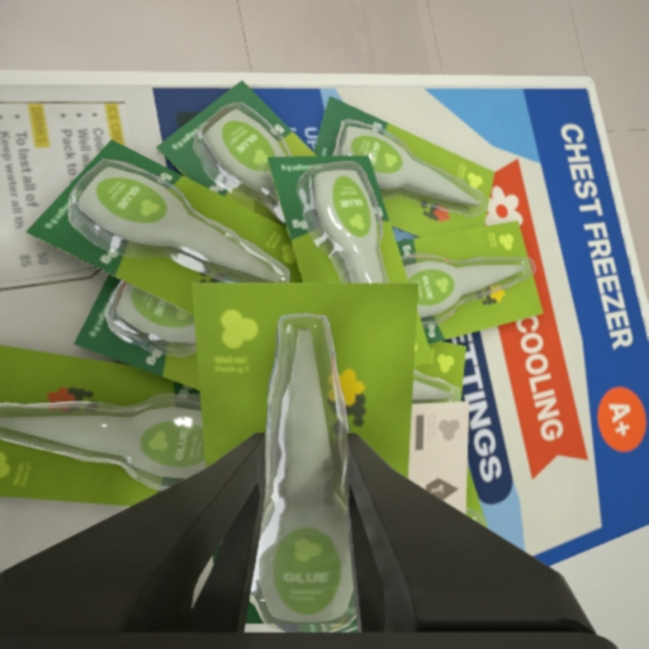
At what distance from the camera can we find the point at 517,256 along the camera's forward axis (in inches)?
10.39

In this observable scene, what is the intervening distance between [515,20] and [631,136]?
0.59 meters

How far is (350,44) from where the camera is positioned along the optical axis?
1226 mm

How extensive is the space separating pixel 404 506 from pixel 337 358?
0.176 ft

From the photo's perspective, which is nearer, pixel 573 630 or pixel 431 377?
pixel 573 630

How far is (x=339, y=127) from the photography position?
0.788ft

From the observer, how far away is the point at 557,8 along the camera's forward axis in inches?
58.92

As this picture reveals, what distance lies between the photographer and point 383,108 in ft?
0.83

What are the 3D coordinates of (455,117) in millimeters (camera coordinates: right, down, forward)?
(83, -131, 268)

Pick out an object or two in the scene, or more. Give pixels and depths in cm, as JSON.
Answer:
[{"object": "green glue packet", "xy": [151, 335], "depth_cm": 18.4}]

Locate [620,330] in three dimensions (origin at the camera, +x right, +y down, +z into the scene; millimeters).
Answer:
(201, 4, 289)

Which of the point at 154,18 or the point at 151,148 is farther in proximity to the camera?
the point at 154,18

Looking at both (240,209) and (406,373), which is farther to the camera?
(240,209)

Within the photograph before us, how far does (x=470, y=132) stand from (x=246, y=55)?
3.554 feet

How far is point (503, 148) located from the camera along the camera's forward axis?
0.28 meters

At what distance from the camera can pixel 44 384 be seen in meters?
0.18

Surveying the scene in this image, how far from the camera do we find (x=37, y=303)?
0.19m

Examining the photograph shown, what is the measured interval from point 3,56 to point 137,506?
1285 millimetres
